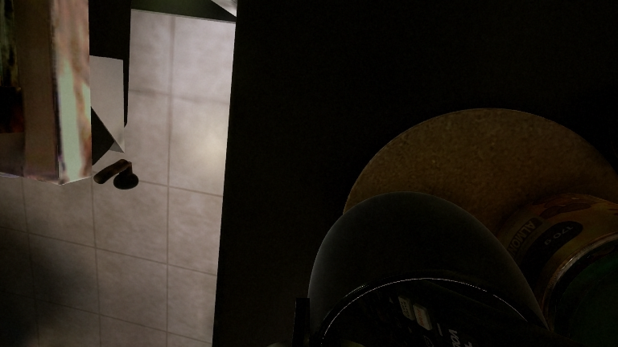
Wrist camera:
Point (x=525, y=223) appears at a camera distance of 18.6 centimetres.
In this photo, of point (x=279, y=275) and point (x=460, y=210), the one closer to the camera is point (x=460, y=210).
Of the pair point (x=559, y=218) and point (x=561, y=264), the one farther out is point (x=559, y=218).
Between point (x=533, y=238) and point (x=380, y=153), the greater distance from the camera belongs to point (x=380, y=153).
